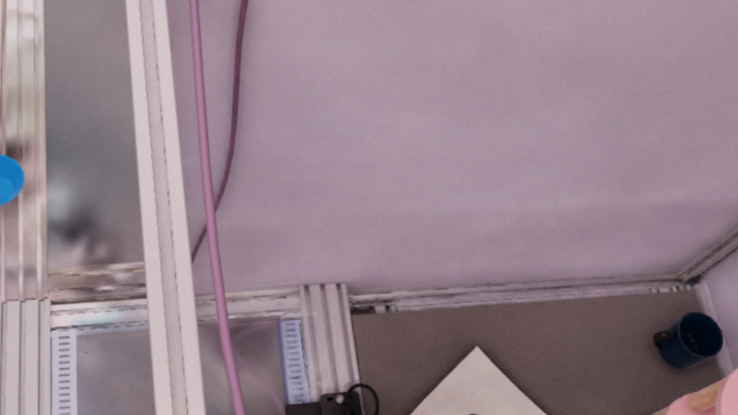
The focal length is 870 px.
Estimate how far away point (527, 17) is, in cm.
94.4
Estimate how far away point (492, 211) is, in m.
1.40
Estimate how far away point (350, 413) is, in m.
1.48
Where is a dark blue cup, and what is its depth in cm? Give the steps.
Location: (685, 337)
Opposite edges: (662, 358), (717, 323)
Size in the image = √((717 − 662)² + (358 − 323)²) = 65 px
Actual size ≈ 11.8 cm
Depth = focal length × actual size ÷ size in the image = 870 × 11.8 ÷ 65 = 157.9 cm
